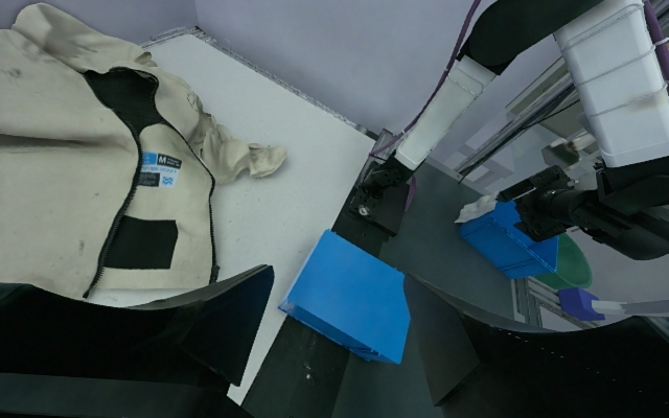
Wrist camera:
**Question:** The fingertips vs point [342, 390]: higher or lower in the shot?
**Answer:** In the shot, the fingertips appear higher than point [342, 390].

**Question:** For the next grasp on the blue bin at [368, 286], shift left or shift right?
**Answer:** Right, judging by the image.

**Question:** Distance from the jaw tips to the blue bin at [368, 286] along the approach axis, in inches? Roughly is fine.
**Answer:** Something like 4 inches.

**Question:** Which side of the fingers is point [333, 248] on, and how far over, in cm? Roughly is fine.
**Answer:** 1 centimeter to the left or so.

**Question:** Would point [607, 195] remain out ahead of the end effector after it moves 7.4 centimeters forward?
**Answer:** yes

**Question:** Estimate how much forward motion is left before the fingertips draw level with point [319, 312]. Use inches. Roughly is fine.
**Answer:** 2 inches more.

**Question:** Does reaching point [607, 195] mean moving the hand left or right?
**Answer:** From what I can see, right.

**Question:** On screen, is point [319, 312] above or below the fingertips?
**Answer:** Point [319, 312] appears below the fingertips in the photo.

